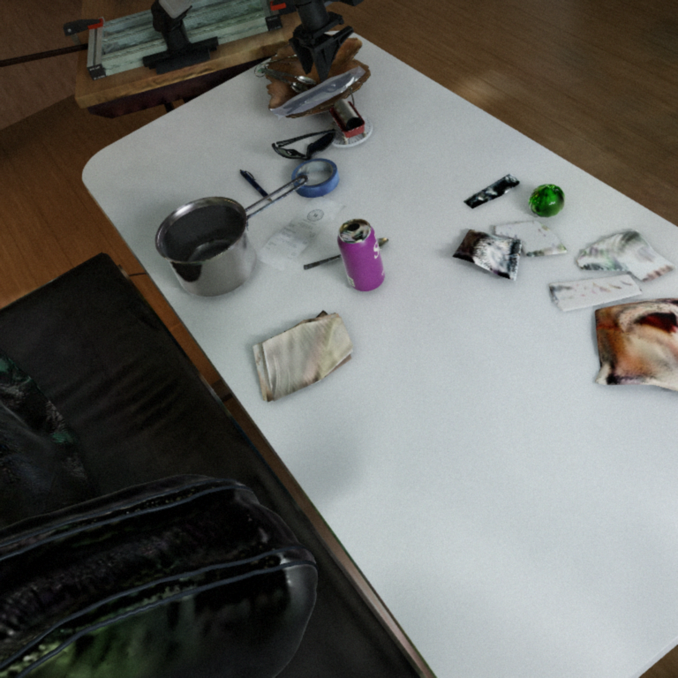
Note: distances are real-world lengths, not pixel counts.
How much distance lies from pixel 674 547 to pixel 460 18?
9.132ft

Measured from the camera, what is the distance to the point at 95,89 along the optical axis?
199.6cm

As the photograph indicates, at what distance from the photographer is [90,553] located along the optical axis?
3.372 ft

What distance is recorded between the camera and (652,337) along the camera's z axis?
116.0 centimetres

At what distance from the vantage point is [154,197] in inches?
66.33

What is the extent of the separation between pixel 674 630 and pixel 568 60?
2476mm

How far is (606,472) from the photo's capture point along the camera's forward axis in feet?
3.518

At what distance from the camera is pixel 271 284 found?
4.726ft

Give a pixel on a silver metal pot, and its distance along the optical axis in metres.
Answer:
(214, 246), 1.535 metres

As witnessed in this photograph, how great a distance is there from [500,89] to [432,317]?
187.5cm

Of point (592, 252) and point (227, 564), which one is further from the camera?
point (592, 252)

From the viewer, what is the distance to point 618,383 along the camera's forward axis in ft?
3.746

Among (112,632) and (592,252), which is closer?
(112,632)

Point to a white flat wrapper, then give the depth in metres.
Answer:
[638, 264], 1.278 metres

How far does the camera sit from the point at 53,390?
66.14 inches

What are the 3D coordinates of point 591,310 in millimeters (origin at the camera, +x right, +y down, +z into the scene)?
(402, -46, 1252)

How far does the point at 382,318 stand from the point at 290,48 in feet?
2.854

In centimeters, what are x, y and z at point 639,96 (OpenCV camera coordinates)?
(103.6, -83.6, 271.4)

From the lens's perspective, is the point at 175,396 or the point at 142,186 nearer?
the point at 175,396

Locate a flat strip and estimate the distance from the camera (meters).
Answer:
(470, 202), 1.462 meters

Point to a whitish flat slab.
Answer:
(537, 238)
